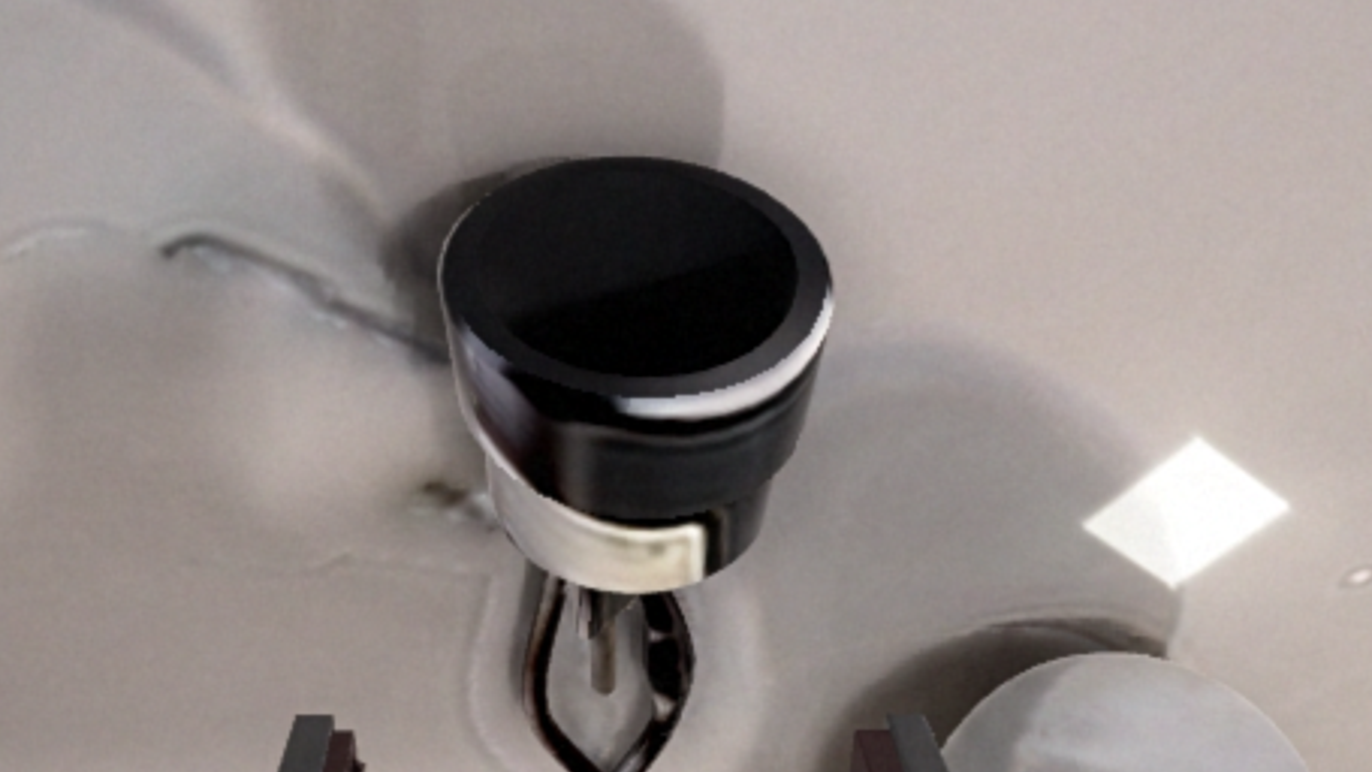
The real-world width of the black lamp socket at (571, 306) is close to 0.039 m.
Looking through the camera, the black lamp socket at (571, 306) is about 0.173 m away.
